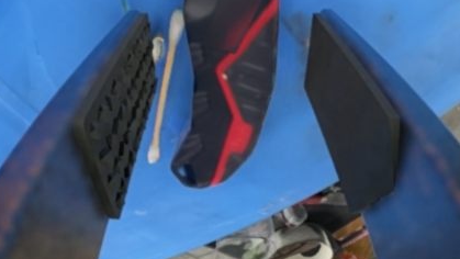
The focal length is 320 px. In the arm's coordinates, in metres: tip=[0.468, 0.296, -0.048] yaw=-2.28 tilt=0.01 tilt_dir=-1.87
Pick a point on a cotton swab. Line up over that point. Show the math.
Cotton swab: at (174, 36)
Where the gripper would land: (229, 28)
Error right in the picture: about -0.019 m
Error up in the picture: about -0.003 m
Picture right, in the arm's axes = (cos(yaw), sin(yaw)) = (cos(-2.28), sin(-2.28)) = (-0.651, -0.759)
Picture up, in the arm's axes = (-sin(yaw), cos(yaw)) = (0.759, -0.651)
Move = error right * picture right + error up * picture up = -0.019 * (-0.651, -0.759) + (-0.003) * (0.759, -0.651) = (0.010, 0.016) m
Goal = tip + move = (0.468, 0.296) + (0.010, 0.016) = (0.478, 0.312) m
Length of the move = sqrt(0.010^2 + 0.016^2) = 0.019 m
Lined up before moving (within 0.02 m)? 0.019 < 0.02, so yes
